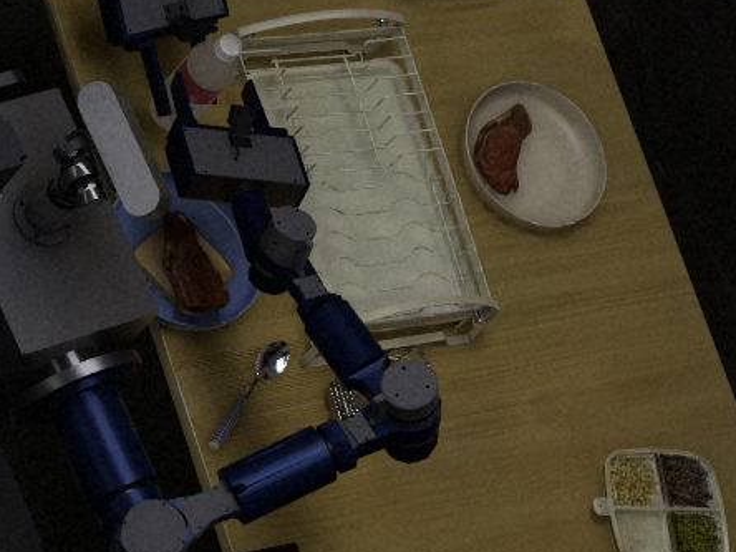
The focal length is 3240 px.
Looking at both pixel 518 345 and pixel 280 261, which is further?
pixel 518 345

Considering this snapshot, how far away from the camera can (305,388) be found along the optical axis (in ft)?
13.206

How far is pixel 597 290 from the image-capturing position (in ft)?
14.067

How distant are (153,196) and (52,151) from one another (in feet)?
0.729

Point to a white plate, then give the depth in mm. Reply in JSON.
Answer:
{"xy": [564, 196], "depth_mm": 4320}

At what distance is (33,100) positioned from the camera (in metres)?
3.567

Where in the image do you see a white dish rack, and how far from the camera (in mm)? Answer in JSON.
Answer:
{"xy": [478, 324], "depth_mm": 4082}

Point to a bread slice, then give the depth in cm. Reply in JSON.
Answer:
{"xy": [151, 254], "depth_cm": 397.6}

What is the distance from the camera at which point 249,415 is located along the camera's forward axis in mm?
3974

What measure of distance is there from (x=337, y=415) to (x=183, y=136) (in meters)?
0.436

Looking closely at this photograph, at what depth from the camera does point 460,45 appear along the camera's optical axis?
4347mm

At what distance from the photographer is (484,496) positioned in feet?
13.388

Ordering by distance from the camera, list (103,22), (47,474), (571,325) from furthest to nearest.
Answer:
1. (47,474)
2. (571,325)
3. (103,22)

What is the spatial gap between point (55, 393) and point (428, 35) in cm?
103.7

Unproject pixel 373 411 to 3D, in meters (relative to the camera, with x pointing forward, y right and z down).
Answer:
(3.486, 0.006, 0.146)

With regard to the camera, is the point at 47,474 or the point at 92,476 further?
the point at 47,474

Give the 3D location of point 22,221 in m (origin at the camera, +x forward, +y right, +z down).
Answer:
(3.491, -0.373, -0.059)

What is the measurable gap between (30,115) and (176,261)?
0.455m

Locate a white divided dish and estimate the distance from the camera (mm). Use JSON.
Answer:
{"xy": [720, 508], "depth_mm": 4205}

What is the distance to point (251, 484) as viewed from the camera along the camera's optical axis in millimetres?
3446

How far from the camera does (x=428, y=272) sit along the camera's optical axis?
4.105 metres
